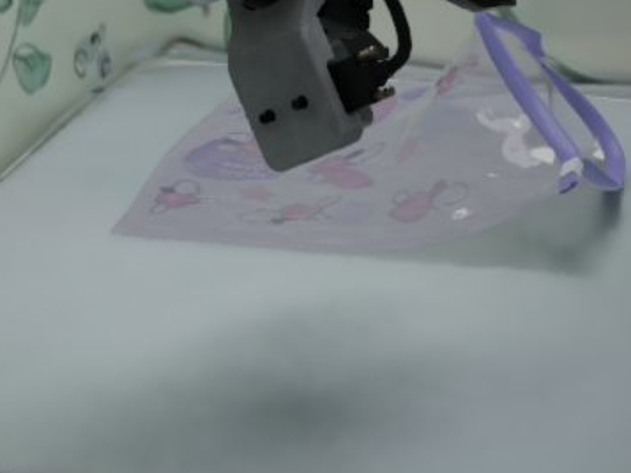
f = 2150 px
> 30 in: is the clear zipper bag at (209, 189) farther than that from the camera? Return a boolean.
True
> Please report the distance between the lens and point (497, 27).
About 48 in.
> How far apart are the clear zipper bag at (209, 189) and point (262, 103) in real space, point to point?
About 11 in.
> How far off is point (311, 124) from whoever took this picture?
About 36 in.
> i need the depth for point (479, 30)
About 46 in.
